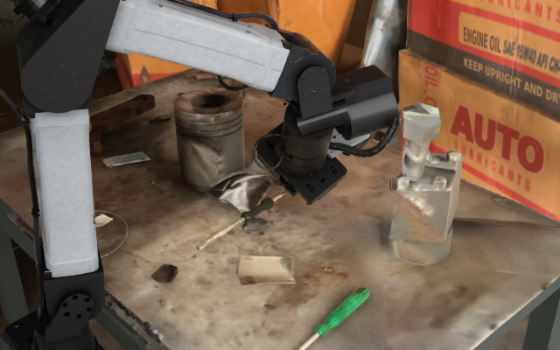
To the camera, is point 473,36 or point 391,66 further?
point 391,66

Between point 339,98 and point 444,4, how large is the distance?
3.161 feet

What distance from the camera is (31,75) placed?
2.123 feet

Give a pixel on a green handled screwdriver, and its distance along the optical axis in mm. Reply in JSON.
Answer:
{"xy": [362, 293], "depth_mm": 982}

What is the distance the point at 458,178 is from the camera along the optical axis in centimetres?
106.5

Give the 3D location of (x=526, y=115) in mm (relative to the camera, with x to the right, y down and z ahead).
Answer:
(502, -122, 1501)

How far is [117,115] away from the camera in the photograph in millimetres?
1392

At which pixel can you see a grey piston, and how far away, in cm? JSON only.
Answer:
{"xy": [212, 114], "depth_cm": 116.9}

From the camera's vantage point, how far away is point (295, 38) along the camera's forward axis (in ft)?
2.557

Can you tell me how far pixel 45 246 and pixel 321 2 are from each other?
1.308 metres

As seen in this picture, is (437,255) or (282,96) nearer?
(282,96)

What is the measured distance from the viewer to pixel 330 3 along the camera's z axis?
192.4cm

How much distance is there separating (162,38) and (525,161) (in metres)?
1.059

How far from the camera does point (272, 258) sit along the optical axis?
42.22 inches

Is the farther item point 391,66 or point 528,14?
point 391,66

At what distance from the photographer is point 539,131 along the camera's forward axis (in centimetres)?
148.0

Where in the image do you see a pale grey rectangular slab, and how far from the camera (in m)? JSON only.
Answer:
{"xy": [108, 163], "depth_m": 1.306}

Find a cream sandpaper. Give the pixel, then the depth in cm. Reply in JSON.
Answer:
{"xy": [269, 270], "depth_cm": 104.8}

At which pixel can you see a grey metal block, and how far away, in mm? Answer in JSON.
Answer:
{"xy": [440, 181], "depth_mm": 983}

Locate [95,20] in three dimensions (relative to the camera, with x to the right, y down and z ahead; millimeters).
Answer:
(-161, -135, 642)

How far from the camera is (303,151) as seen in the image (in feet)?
2.695

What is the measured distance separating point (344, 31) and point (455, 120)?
17.20 inches
